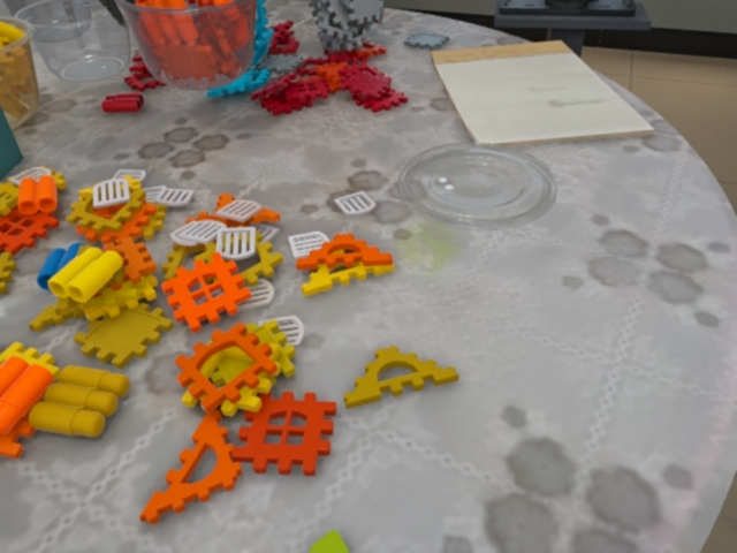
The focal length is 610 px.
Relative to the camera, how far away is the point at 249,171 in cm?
60.5

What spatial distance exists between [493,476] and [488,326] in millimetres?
118

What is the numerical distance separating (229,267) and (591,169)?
355 mm

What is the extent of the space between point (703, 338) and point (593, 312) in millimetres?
70

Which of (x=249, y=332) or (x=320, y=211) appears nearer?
(x=249, y=332)

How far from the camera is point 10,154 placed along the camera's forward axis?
62.0 cm

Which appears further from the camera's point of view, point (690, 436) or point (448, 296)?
point (448, 296)

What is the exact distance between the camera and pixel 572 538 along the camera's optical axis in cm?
30.5

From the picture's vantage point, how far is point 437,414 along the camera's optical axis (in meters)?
0.37

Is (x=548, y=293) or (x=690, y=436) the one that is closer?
(x=690, y=436)

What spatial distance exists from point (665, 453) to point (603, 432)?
33 mm

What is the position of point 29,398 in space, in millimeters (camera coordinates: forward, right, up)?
(360, -201, -72)

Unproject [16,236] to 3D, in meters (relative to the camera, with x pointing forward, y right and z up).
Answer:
(0.515, -0.297, 0.034)

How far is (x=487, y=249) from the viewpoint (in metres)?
0.49

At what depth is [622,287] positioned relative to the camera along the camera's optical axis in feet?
1.48

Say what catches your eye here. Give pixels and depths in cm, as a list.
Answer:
- dark yellow toy (74,413): 35.7 cm
- clear round lid (509,183): 56.4 cm
- cream rectangular slab (546,100): 69.2 cm

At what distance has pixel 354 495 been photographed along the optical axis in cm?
32.7

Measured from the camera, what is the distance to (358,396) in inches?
14.58
